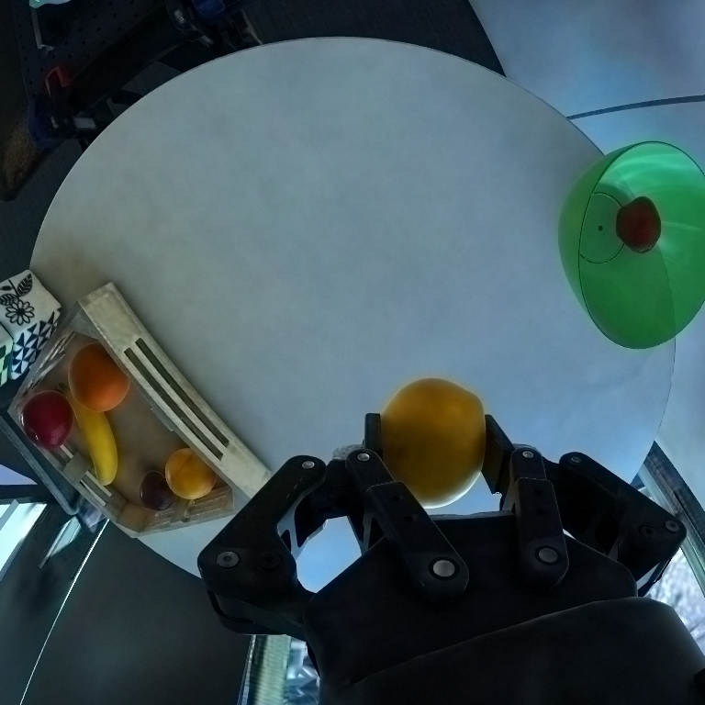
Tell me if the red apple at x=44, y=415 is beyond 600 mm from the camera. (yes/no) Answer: No.
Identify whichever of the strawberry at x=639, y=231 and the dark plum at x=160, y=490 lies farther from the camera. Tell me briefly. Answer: The dark plum.
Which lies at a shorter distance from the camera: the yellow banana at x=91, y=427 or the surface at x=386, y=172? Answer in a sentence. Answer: It looks like the surface at x=386, y=172 is nearer.
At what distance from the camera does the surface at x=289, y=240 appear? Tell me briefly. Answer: Around 273 mm.
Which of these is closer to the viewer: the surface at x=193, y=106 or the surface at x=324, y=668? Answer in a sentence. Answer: It looks like the surface at x=324, y=668 is nearer.
